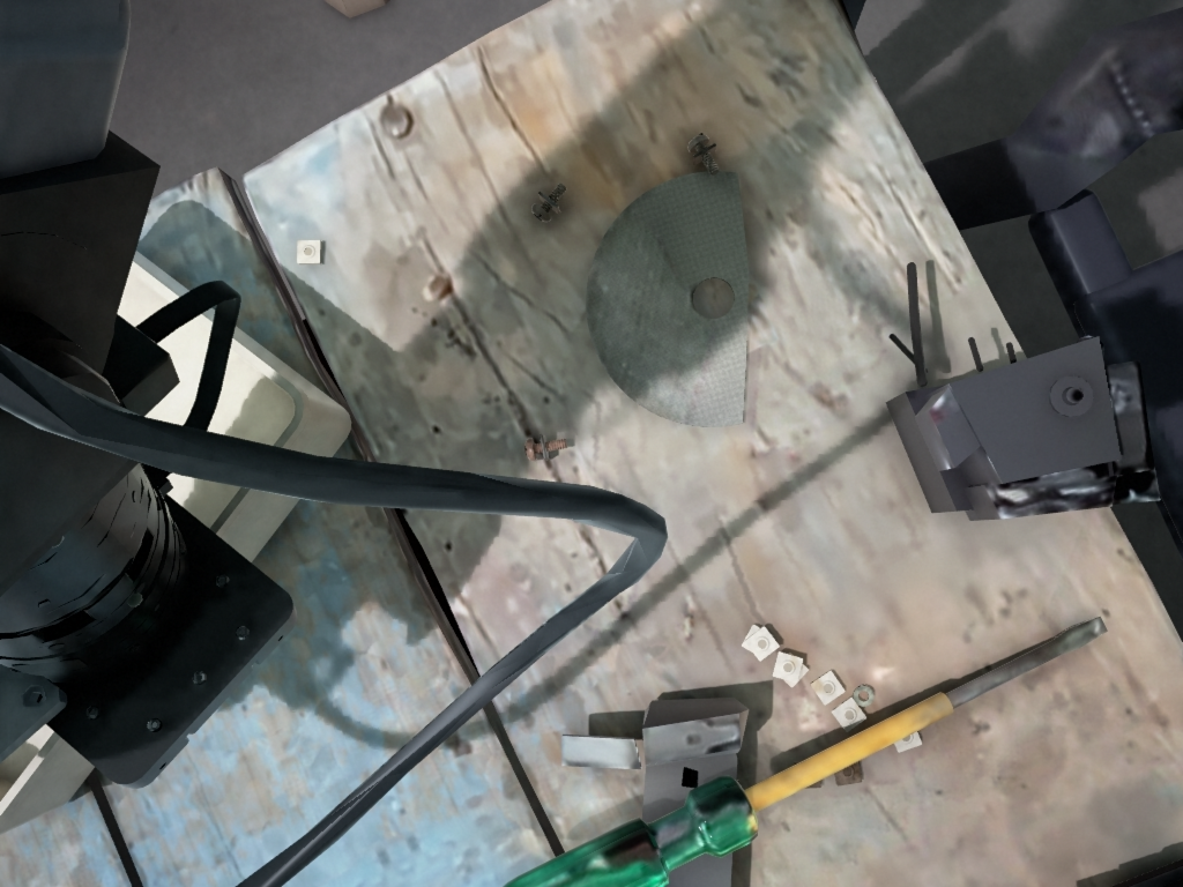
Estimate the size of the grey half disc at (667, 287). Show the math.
Real span ≈ 9.2 cm
Opposite edges: (667, 181), (667, 419)
Span in pixels = 419 - 181 = 238 px
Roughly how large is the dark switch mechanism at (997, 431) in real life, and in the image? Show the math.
Real span ≈ 8.1 cm
Opposite edges: (902, 444), (1146, 413)
Span in pixels = √((1146 - 902)² + (444 - 413)²) = 246 px
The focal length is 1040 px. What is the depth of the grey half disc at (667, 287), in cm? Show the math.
Depth = focal length · real span / span in pixels = 1040 · 9.2 / 238 = 40.2 cm
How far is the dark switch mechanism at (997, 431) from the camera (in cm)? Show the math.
Depth = focal length · real span / span in pixels = 1040 · 8.1 / 246 = 34.2 cm
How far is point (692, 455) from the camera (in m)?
0.397
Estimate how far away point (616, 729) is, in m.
0.391
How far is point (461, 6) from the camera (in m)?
1.130
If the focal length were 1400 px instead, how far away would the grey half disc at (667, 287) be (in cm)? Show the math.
Depth = focal length · real span / span in pixels = 1400 · 9.2 / 238 = 54.1 cm
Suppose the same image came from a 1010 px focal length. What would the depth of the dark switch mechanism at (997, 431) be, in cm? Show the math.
Depth = focal length · real span / span in pixels = 1010 · 8.1 / 246 = 33.3 cm
